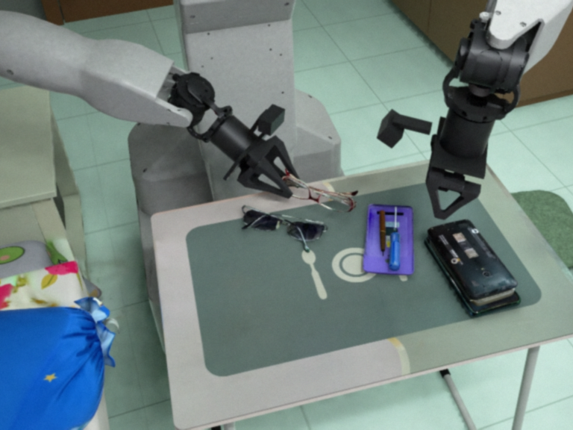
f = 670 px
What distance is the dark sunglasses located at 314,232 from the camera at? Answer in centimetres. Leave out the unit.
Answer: 104.4
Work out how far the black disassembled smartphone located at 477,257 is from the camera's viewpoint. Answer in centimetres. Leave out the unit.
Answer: 94.8
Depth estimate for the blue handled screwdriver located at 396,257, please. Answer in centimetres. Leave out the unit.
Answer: 98.6
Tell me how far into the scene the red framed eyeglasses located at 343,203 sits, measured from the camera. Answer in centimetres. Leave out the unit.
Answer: 104.5
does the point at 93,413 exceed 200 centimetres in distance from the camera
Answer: Nope.
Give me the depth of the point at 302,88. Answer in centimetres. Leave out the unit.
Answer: 238.0
